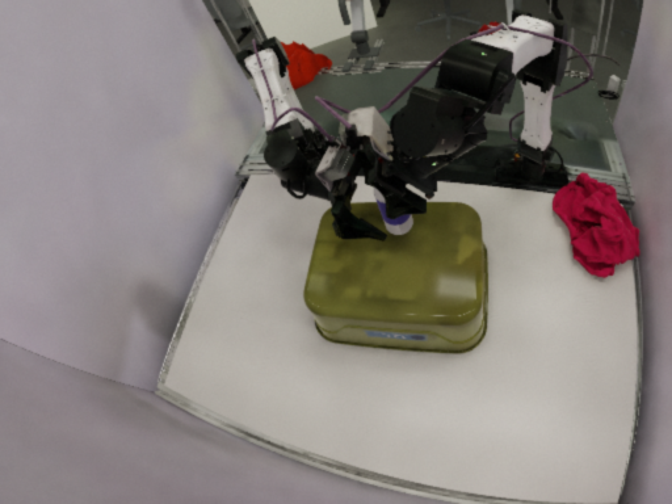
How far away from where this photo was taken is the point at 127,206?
0.73 metres

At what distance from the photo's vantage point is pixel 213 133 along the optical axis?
983 millimetres

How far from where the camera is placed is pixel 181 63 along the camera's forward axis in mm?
805

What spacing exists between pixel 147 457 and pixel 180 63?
94.8cm

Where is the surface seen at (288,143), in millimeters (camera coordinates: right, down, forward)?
(-76, -172, 520)

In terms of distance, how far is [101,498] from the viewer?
0.18 metres

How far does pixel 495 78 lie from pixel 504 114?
0.71 meters

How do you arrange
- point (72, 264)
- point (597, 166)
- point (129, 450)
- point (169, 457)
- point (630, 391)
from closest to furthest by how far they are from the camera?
point (129, 450) → point (169, 457) → point (630, 391) → point (72, 264) → point (597, 166)

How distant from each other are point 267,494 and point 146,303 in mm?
635

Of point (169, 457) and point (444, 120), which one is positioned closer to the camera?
point (444, 120)

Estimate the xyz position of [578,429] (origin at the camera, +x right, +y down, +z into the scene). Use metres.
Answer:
(0.473, 0.347, 0.484)

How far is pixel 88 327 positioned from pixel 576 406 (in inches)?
42.25

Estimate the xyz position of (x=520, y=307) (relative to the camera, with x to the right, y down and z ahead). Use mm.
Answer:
(390, 118, 643)

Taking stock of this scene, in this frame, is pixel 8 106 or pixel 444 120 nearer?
pixel 444 120

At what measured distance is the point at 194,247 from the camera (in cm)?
97.4

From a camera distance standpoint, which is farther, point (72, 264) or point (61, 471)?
point (72, 264)

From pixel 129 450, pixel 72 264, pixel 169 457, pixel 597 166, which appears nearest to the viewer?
pixel 129 450

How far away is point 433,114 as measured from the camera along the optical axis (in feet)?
0.99

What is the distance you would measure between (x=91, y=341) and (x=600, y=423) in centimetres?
112.8

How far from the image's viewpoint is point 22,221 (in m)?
0.47

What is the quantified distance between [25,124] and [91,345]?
521 millimetres

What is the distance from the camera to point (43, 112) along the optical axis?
1.563ft

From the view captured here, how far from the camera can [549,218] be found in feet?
2.34
